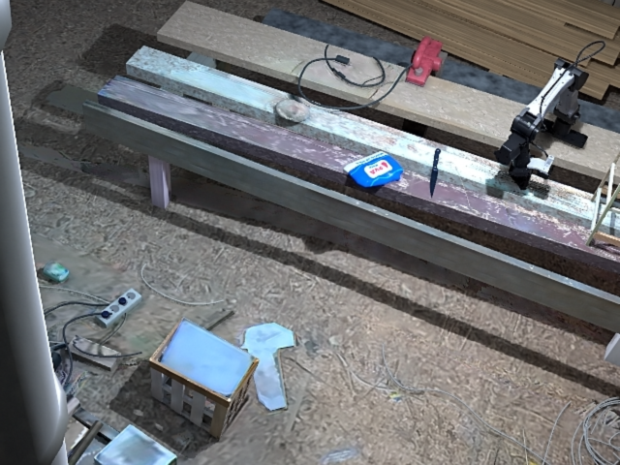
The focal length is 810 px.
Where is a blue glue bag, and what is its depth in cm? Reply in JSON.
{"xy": [380, 169], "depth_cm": 271.5}
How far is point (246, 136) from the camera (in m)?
2.813
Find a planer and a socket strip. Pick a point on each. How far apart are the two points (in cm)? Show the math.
Planer: pixel (419, 75), depth ≈ 309.2 cm
Socket strip: pixel (127, 297), depth ≈ 298.9 cm
Offset in the image plane ≈ 138.0 cm
Depth offset = 309.2 − 298.9 = 10.3 cm
Total distance = √(offset in the image plane² + depth offset²) = √(138.0² + 10.3²) = 138.4 cm
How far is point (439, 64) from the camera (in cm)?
313.3
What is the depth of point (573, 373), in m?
2.948
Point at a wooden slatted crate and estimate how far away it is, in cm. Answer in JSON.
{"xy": [219, 426], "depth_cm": 263.9}
